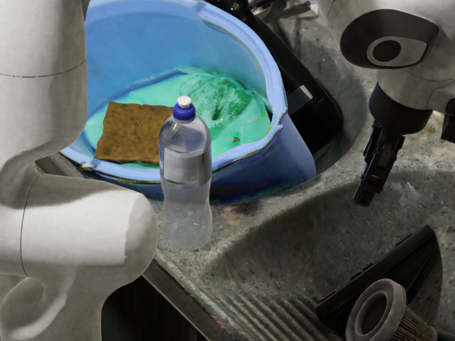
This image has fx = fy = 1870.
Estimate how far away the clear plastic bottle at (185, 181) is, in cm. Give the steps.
Real span ≈ 6.4 cm
Endpoints: (160, 182), (210, 181)
Span in the image = √((210 − 160)² + (182 − 181)²) = 50 px
Depth = focal length × real span ÷ span in the image = 1870 × 6.4 ÷ 50 = 239.4 cm
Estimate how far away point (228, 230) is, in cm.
246.7
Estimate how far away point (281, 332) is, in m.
2.37
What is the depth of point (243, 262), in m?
2.46
